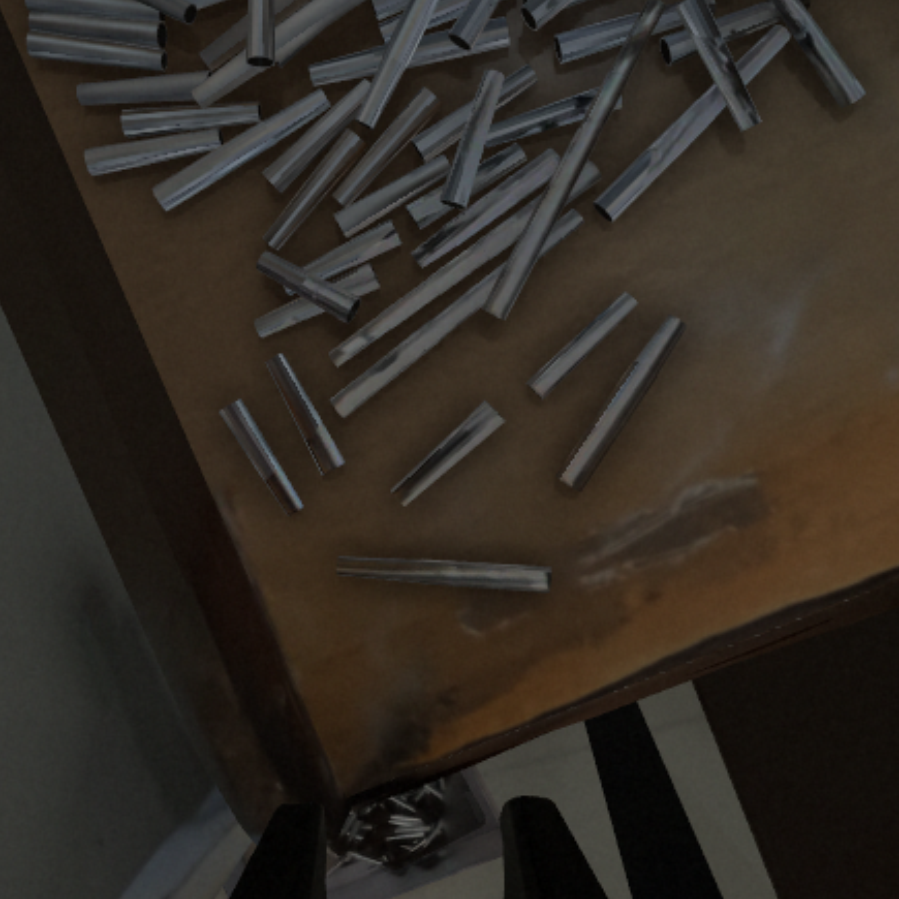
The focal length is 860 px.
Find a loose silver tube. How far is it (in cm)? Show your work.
Position in the image: (633, 395)
Edge pixels: (567, 485), (679, 318)
Apparent size = sqrt((679 - 567)^2 + (485 - 318)^2) = 201 px
Actual size ≈ 5.9 cm
Depth = focal length * actual size / apparent size = 860 * 5.9 / 201 = 25.2 cm
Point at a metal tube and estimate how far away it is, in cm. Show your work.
Position in the image: (315, 294)
Edge pixels: (257, 262), (356, 311)
Apparent size = sqrt((356 - 257)^2 + (311 - 262)^2) = 110 px
Actual size ≈ 3.3 cm
Depth = focal length * actual size / apparent size = 860 * 3.3 / 110 = 25.8 cm
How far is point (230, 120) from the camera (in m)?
0.263
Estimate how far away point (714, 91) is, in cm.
24.9
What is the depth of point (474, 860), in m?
0.864
